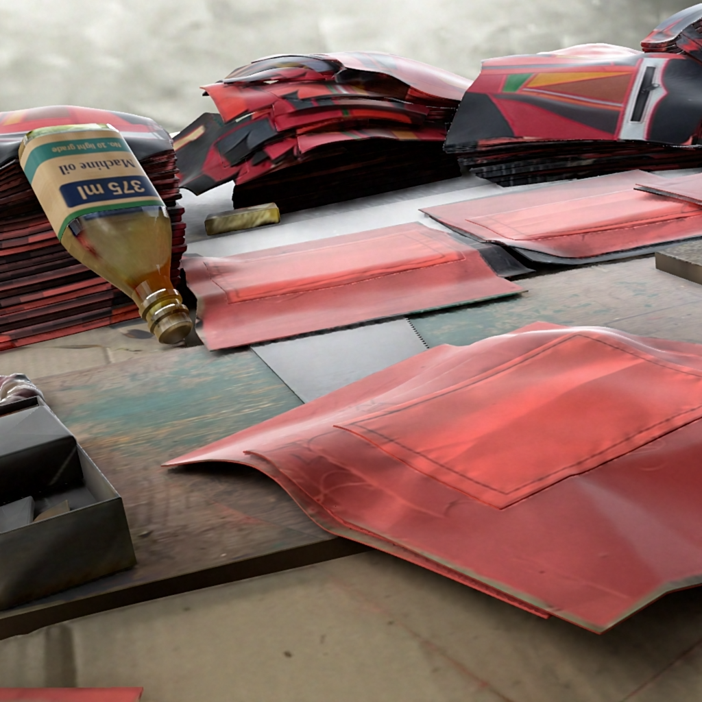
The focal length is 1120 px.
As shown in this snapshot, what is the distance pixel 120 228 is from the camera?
0.81 metres

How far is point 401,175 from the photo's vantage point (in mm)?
1199

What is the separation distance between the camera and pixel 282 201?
3.803 ft

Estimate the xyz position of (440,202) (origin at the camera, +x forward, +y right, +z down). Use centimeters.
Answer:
(108.9, 8.7, -14.5)

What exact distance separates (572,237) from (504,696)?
542 millimetres

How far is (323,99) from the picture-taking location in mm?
1144

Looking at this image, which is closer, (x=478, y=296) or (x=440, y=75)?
(x=478, y=296)

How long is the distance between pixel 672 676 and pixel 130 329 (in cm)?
57.9

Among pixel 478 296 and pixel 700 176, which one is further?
pixel 700 176

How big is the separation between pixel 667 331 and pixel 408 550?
290mm

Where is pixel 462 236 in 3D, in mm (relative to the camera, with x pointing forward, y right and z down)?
(927, 92, -95)

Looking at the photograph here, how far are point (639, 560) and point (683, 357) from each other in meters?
0.22

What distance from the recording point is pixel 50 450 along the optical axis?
1.679ft

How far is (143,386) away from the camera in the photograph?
69.0 centimetres

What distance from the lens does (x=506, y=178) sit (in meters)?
1.11

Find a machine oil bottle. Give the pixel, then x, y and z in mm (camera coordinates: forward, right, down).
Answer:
(99, 222), at (799, -180, -92)

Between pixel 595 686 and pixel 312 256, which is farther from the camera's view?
pixel 312 256

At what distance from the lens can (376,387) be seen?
2.023 feet
